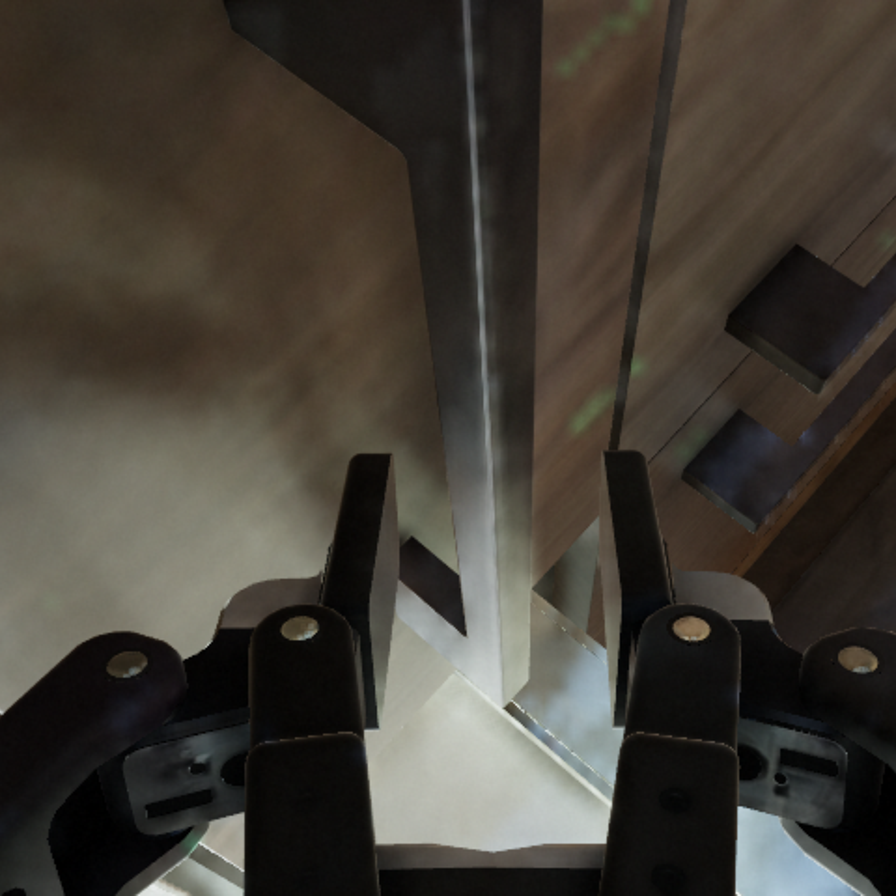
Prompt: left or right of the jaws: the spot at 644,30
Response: Right

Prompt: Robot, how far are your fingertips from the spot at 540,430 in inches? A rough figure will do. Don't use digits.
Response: Four inches

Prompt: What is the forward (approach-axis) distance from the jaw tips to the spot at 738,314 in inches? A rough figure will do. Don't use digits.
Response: Seven inches

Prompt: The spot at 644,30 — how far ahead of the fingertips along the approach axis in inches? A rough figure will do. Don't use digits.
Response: Two inches

